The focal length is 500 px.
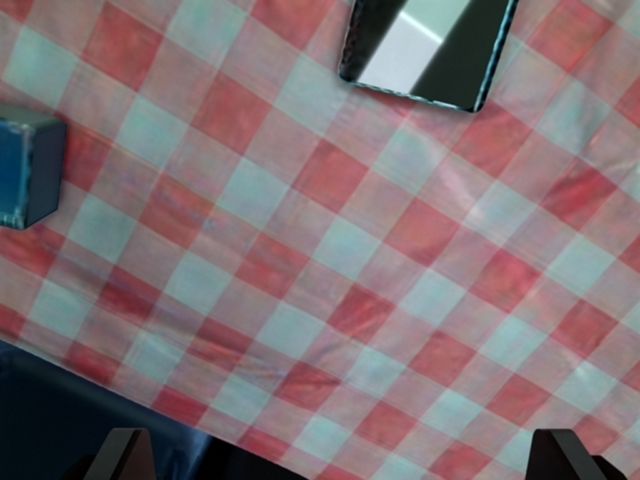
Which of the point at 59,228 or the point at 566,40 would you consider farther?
the point at 59,228

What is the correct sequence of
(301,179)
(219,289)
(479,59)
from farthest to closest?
(219,289) > (301,179) > (479,59)

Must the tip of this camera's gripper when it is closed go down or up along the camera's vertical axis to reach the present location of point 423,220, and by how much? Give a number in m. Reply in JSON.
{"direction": "up", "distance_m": 0.059}

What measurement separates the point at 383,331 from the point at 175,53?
0.193 meters

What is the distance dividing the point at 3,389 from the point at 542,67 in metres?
0.494

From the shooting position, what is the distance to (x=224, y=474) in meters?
0.538

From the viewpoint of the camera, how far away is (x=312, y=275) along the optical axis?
292mm

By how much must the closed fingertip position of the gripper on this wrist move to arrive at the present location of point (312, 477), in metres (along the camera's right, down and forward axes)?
(-0.010, 0.116, 0.225)

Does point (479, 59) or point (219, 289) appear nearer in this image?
point (479, 59)

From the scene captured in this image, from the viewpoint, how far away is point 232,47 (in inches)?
9.82

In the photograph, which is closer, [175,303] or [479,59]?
[479,59]

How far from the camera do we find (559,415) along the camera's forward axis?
329 mm

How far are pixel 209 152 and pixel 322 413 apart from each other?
18.0 cm

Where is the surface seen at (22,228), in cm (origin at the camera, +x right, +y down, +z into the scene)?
(-14.3, -0.6, 24.1)

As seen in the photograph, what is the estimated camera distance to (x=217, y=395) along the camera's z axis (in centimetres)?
32.1

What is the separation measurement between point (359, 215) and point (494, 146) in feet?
0.265

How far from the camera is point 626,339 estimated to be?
309 millimetres

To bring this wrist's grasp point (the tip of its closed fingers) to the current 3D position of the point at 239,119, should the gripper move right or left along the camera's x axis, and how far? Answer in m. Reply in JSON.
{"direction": "left", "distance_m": 0.047}

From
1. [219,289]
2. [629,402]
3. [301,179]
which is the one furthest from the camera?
[629,402]

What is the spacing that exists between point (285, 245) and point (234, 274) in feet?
0.116

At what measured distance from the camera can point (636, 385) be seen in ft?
1.053

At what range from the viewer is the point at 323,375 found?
0.316 metres

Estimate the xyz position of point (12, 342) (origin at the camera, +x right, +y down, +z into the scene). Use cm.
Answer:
(-18.8, 6.2, 30.6)

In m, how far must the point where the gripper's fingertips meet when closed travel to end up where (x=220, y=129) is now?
0.187

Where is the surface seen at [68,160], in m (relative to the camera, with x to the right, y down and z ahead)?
(-0.134, -0.042, 0.268)

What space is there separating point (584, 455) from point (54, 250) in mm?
278

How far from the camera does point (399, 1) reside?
0.767 ft
